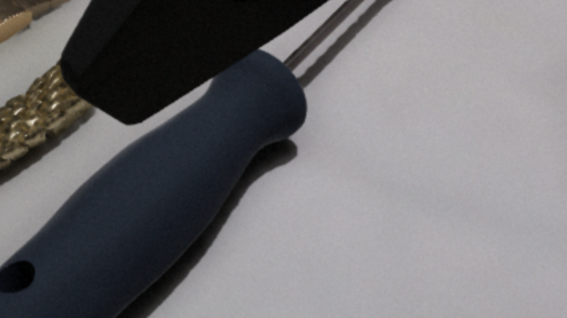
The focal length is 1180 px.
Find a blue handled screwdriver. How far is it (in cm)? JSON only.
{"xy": [82, 295], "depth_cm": 23.1}
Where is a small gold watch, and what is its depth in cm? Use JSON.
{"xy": [51, 116], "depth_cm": 28.0}
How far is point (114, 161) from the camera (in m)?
0.255
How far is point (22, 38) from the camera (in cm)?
31.2
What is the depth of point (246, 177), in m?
0.283
